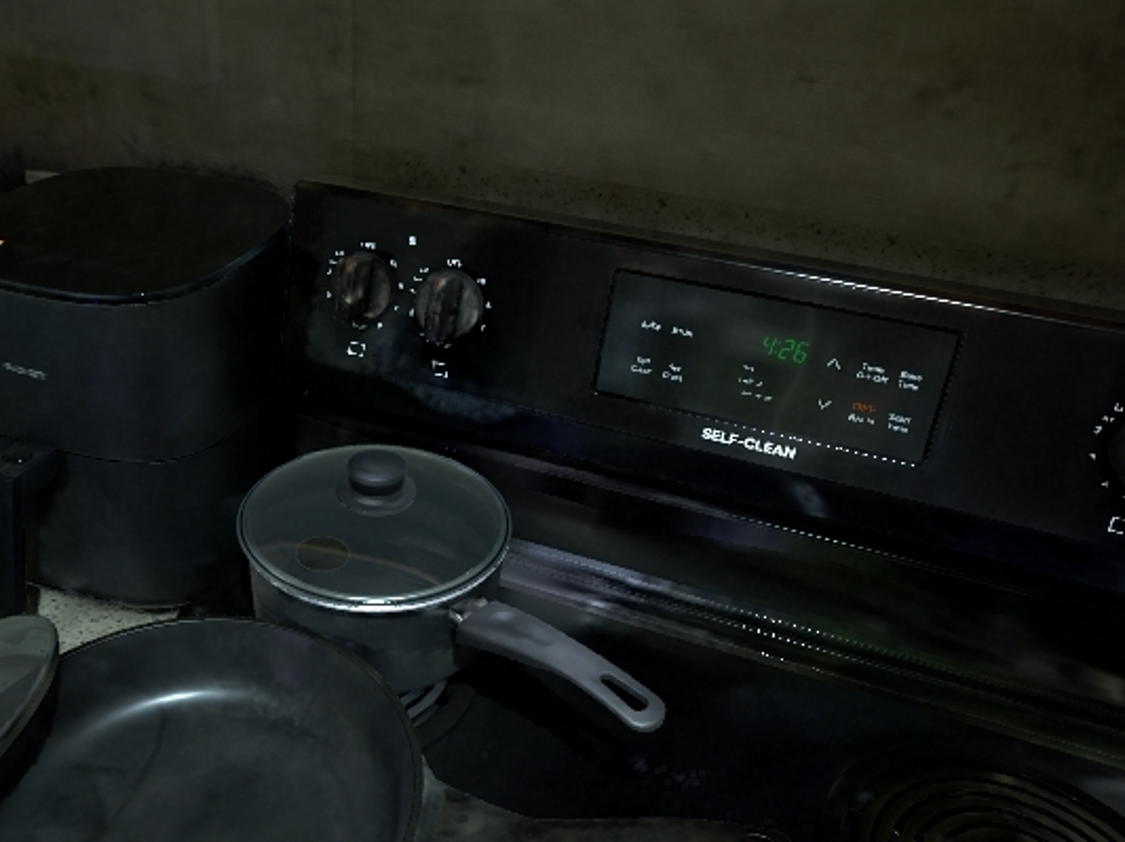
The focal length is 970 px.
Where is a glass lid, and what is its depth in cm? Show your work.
Position in the image: (361, 556)
Edge pixels: (236, 526), (512, 526)
Size in pixels = 512 - 236 = 276 px
Real size ≈ 19.4 cm
Distance from the camera = focal length × real size / size in pixels = 970 × 19.4 / 276 = 68.2 cm
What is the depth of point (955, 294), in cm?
62.5
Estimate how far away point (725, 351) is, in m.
0.681
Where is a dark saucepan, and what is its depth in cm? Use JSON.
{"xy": [412, 657], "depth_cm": 65.4}
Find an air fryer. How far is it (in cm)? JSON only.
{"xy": [188, 541], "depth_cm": 78.4}
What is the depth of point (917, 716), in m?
0.704
